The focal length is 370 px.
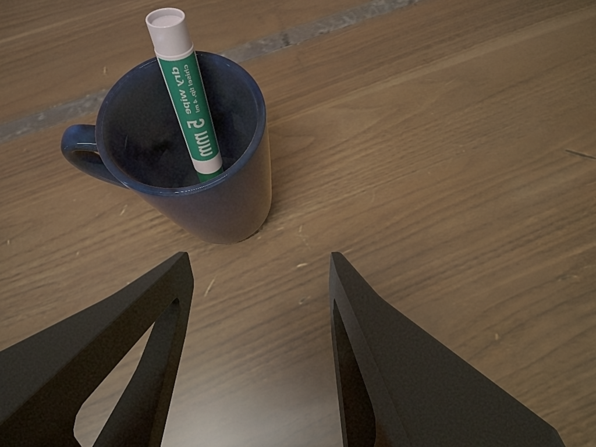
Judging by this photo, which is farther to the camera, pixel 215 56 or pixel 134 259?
pixel 134 259

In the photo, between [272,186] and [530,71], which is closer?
[272,186]

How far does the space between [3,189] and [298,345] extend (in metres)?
0.250

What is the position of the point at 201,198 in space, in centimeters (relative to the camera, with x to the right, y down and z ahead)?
(-4.4, -1.1, 16.6)

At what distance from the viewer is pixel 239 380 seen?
229mm

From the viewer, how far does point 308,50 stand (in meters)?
0.316

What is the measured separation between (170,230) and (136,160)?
0.239 ft

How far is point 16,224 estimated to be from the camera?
10.56 inches

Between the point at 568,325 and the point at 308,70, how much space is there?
26.5 centimetres

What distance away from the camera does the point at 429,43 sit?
31.5 centimetres

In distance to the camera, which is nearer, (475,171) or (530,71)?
(475,171)

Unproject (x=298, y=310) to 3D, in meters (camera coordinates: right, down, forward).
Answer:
(0.001, 0.058, 0.243)

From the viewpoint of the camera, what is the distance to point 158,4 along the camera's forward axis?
33.8 cm

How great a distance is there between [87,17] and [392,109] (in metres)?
0.288

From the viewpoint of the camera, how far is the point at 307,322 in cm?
24.0

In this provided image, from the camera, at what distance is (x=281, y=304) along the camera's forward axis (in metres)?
0.244

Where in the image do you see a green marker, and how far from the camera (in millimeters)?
(195, 122), 197 millimeters

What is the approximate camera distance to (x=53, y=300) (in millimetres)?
249
